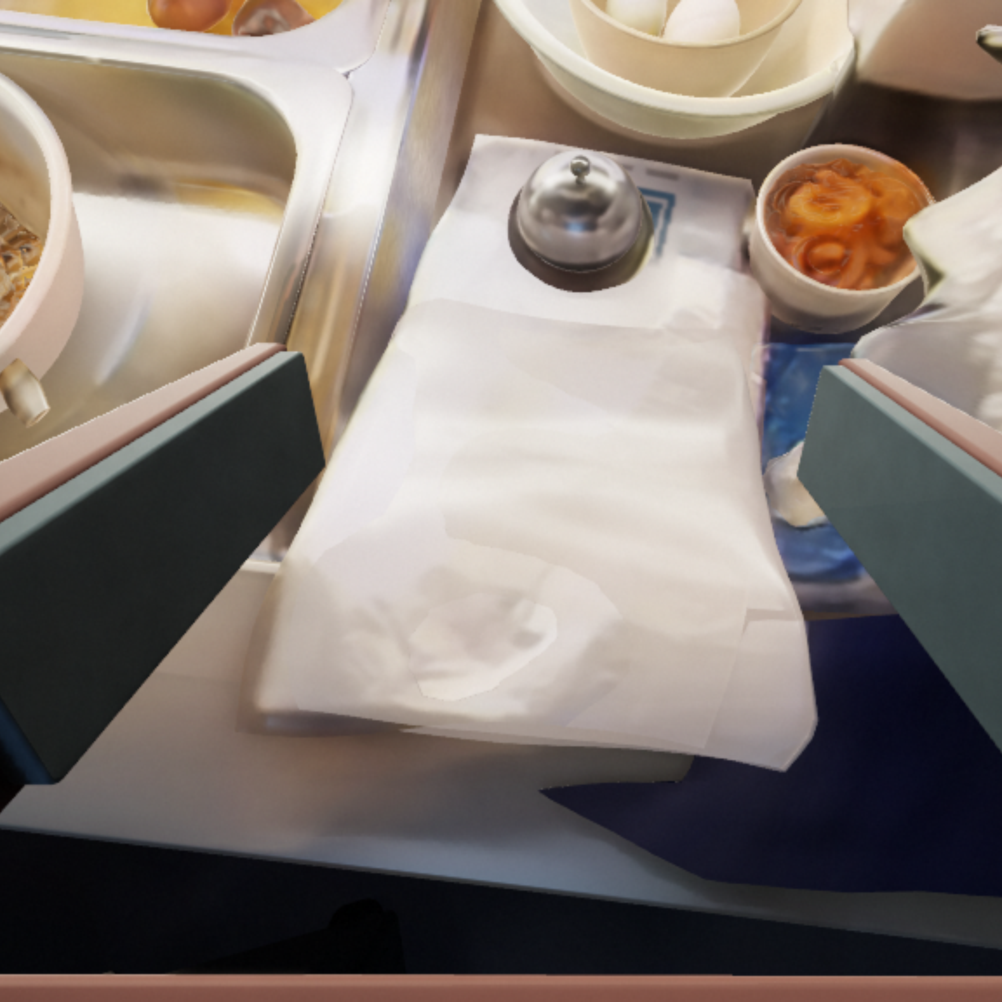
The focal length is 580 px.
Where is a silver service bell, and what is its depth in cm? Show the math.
Location: (581, 220)
Edge pixels: (507, 220), (652, 220)
Size in pixels = 652 - 507 = 145 px
Real size: about 8.3 cm
Distance = focal length * real size / size in pixels = 580 * 8.3 / 145 = 33.2 cm
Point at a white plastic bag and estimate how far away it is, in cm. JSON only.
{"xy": [682, 540], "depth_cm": 23.6}
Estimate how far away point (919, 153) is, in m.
0.33
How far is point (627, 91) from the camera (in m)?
0.31
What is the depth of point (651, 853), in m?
0.21
